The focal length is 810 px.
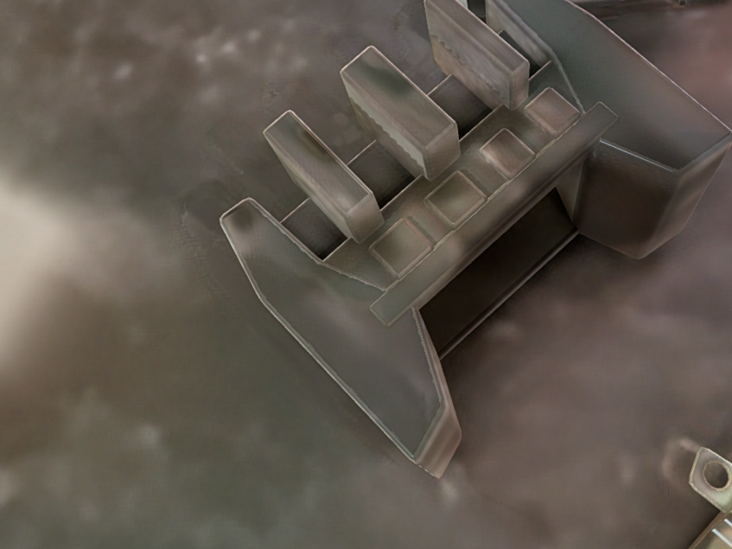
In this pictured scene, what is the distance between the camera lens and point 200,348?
21.7cm

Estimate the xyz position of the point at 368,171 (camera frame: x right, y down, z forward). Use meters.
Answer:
(0.001, -0.021, 0.165)

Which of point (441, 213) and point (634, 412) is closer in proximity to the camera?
point (441, 213)

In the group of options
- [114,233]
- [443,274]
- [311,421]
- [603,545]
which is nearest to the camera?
[443,274]

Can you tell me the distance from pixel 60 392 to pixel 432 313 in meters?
0.10

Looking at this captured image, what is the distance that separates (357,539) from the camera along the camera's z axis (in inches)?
7.70

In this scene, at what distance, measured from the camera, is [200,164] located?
0.23 meters

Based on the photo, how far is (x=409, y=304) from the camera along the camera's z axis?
14.7 centimetres

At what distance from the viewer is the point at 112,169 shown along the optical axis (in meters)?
0.24

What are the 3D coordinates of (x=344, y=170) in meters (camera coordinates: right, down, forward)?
(-0.004, -0.018, 0.143)

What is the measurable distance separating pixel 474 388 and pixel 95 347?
0.10m

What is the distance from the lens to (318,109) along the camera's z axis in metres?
0.23

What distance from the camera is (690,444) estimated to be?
189 millimetres

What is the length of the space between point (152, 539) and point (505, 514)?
0.286ft

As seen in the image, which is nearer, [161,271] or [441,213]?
[441,213]

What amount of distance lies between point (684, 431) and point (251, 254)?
0.364ft

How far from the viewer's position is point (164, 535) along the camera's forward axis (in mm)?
204
